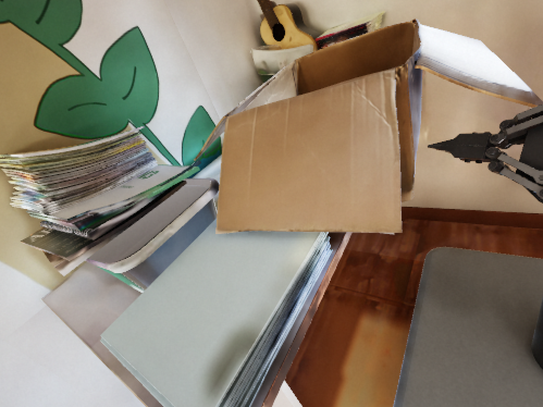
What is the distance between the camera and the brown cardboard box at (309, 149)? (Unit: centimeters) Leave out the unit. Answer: 37.7
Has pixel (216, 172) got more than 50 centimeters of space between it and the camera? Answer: yes
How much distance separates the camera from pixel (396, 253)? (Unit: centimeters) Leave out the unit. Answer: 123.7
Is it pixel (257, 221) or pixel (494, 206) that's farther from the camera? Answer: pixel (494, 206)
